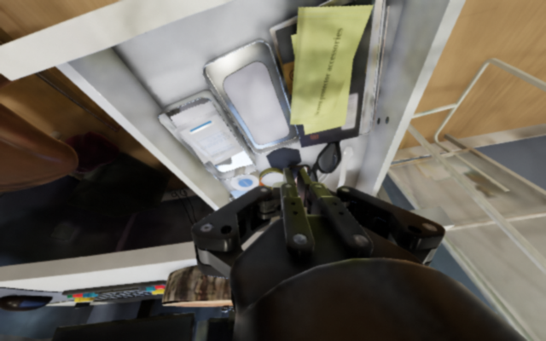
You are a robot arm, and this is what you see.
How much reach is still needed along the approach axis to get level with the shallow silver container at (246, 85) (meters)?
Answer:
0.08 meters more.
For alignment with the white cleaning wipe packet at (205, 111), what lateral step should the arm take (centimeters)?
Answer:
11 centimeters to the left.
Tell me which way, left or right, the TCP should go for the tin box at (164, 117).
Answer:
Easy: left.
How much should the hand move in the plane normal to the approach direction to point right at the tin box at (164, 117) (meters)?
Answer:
Move the gripper 0.16 meters to the left and 0.05 meters up.
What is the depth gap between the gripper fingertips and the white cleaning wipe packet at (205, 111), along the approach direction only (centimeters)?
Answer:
Approx. 9 centimeters.
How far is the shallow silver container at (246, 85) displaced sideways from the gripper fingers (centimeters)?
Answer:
Just about 5 centimeters to the left.
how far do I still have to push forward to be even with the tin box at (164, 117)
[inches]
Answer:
About 4 inches along the axis.
